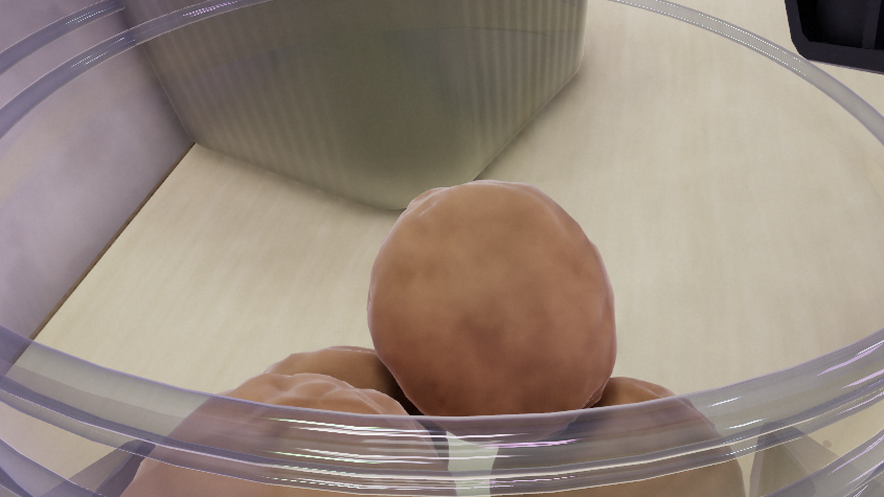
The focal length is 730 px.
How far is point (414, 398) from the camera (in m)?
0.10
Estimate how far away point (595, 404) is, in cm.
10.1
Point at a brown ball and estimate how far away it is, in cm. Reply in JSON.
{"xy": [520, 342], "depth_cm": 8.8}
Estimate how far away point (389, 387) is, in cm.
10.2
